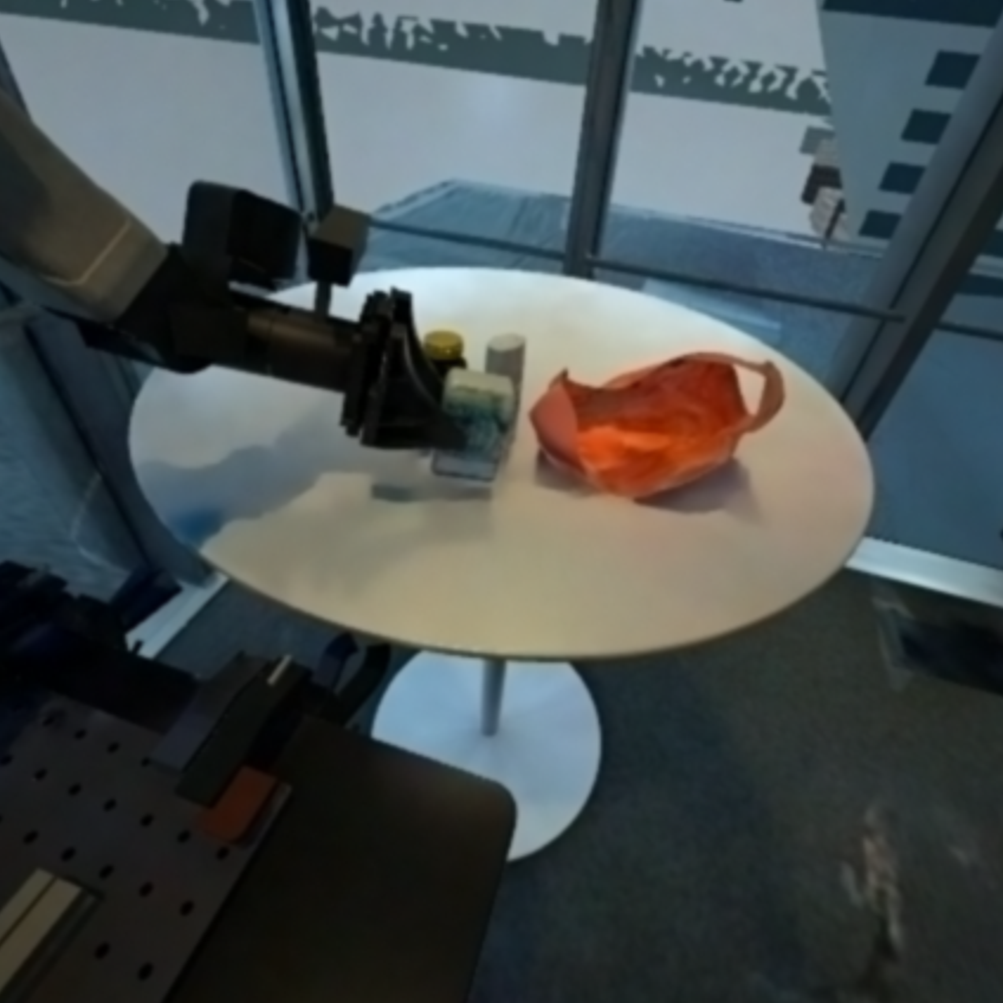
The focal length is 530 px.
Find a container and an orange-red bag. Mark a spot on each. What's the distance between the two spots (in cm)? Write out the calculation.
Container: at (474, 393), depth ≈ 42.8 cm
Orange-red bag: at (611, 441), depth ≈ 61.0 cm
Gap across the image ≈ 14.1 cm
Depth gap = 61.0 - 42.8 = 18.2 cm
Straight-line distance = sqrt(gap across the image^2 + depth gap^2) = sqrt(14.1^2 + 18.2^2) = 23.0 cm
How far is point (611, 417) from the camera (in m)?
0.65
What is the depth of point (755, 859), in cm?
122.1
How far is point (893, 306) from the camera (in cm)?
162.2
